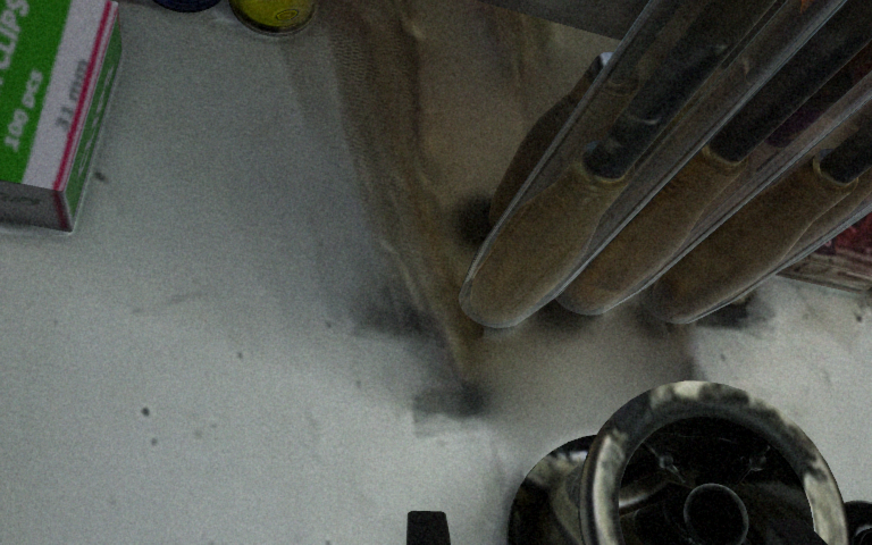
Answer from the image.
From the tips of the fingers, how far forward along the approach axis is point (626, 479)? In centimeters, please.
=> Close to 8.9 cm.
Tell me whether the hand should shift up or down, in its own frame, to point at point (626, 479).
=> Move down.
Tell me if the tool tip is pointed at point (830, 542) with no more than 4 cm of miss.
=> no
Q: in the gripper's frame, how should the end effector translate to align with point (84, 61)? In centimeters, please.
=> About 13.7 cm left and 10.1 cm up.
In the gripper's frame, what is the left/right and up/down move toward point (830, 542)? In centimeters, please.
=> Shift 7.5 cm right and 2.8 cm down.
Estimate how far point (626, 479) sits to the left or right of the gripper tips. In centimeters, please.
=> Best guess: 2.4 cm right.
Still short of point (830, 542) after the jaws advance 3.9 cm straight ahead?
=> yes
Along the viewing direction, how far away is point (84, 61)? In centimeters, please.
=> That's 31.0 cm.
